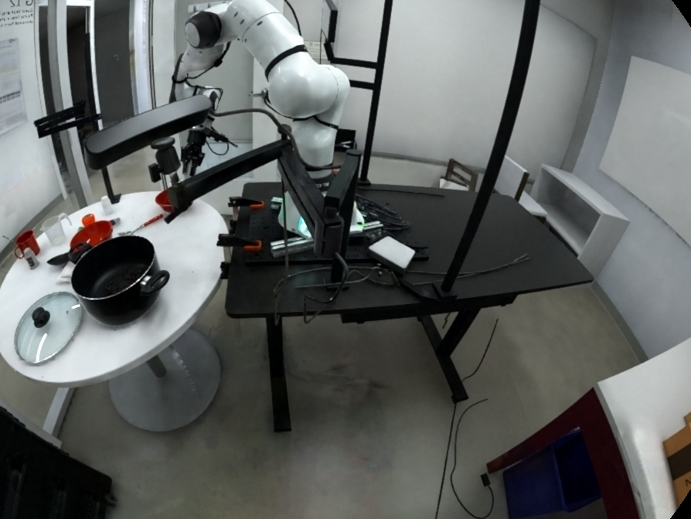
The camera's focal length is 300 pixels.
Q: Can you measure the glass pot lid located at x=43, y=338 to the surface at x=284, y=471 (cm)? Number only.
A: 96.2
Q: Pick the nearer of the glass pot lid located at x=43, y=338 and the black pot located at x=101, y=271.
A: glass pot lid
Q: Would the surface at x=496, y=387 be more than 300 cm from the camera in this shot?
A: no
Q: the camera and the surface at x=464, y=200 less than 200 cm apart?
A: yes
Q: What's the distance to the surface at x=284, y=471 from the camera position (cm)? Number only.
A: 94.1
Q: Estimate the camera's range to the surface at x=525, y=29. In cm, please. Number only.
A: 30.7
Q: I need the actual distance from the surface at x=370, y=408 to the black pot located at x=101, y=271, not the on-screen one. In cm, please. Number only.
A: 118.0
